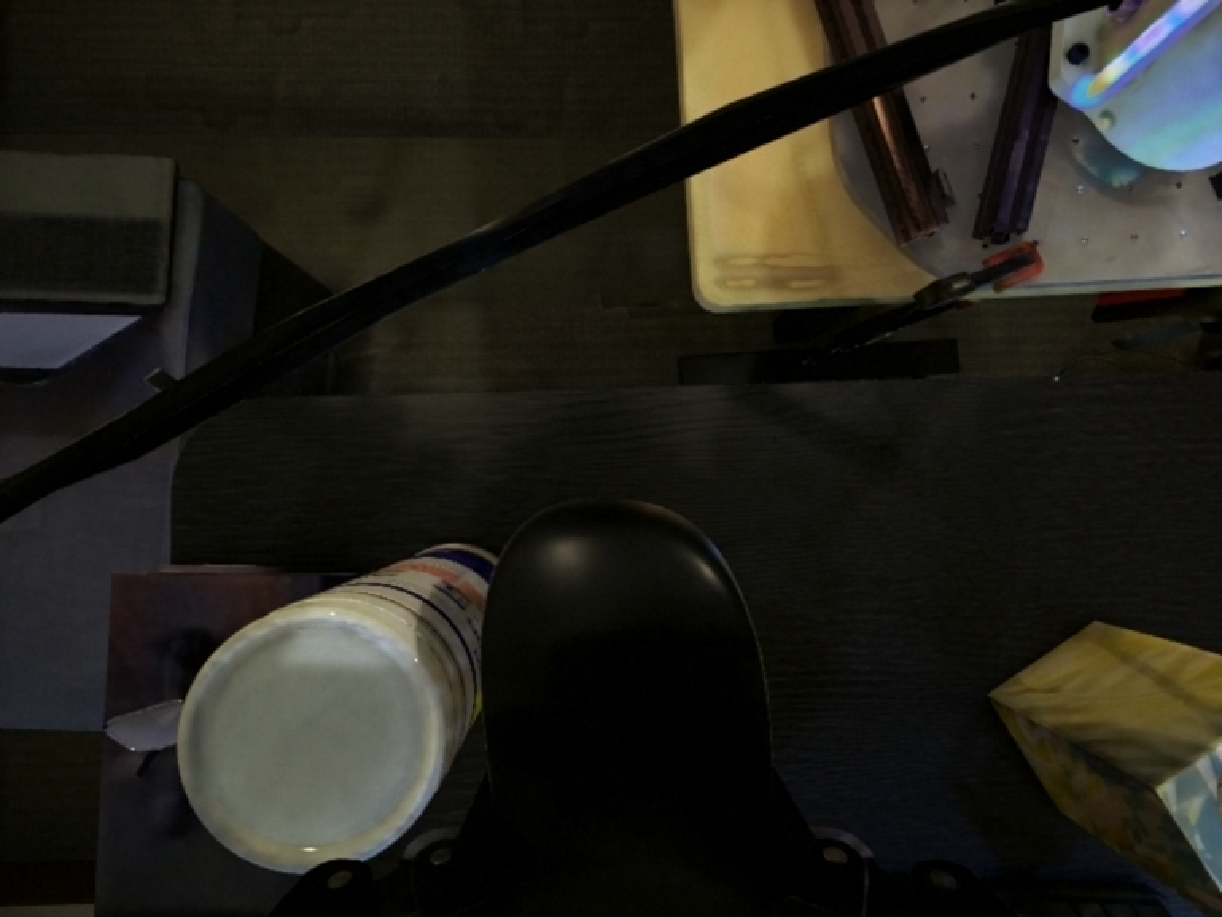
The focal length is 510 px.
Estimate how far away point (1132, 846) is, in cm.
34.5
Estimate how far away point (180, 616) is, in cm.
35.4
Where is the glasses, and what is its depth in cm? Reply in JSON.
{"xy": [137, 731], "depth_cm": 33.7}
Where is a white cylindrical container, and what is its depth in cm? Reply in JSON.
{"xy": [261, 742], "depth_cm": 20.6}
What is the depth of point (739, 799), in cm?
11.7
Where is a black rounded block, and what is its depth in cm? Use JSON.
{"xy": [586, 723], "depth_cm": 11.9}
